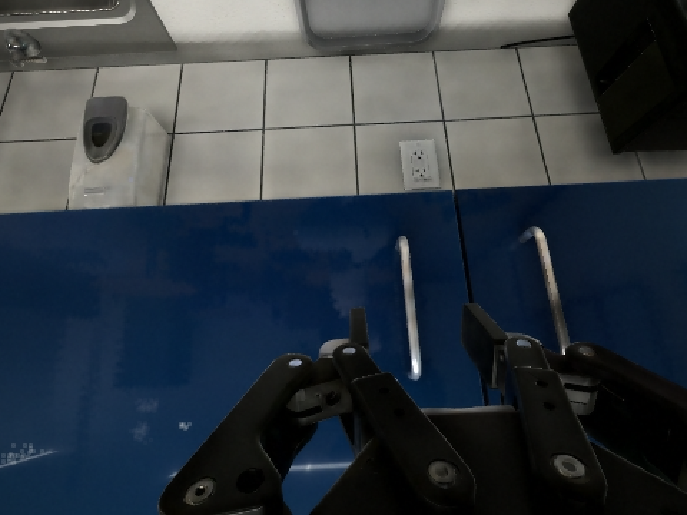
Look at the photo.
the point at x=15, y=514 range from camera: 24 centimetres.
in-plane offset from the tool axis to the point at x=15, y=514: Left 26 centimetres, then down 16 centimetres.
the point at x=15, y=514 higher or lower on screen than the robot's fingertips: Lower.
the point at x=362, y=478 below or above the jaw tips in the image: Below.
